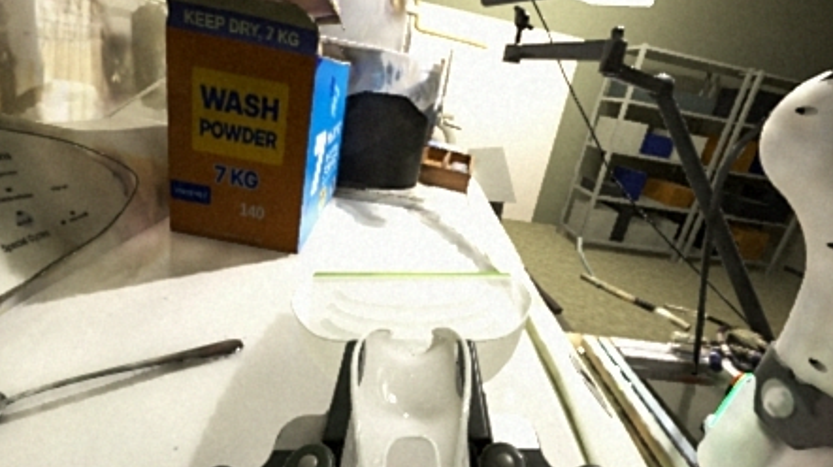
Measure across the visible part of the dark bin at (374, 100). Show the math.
Physical size ≈ 27.0 cm
Opposite edges: (381, 49), (381, 189)
Size in pixels = 189 - 49 = 140 px
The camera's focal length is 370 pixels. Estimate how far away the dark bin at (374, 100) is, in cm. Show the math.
Depth = focal length · physical size / size in pixels = 370 · 27.0 / 140 = 71.4 cm
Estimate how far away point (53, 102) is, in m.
0.712
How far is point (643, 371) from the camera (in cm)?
55.3
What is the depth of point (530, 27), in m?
0.741
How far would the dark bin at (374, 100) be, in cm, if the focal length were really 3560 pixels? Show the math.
Depth = focal length · physical size / size in pixels = 3560 · 27.0 / 140 = 686.6 cm
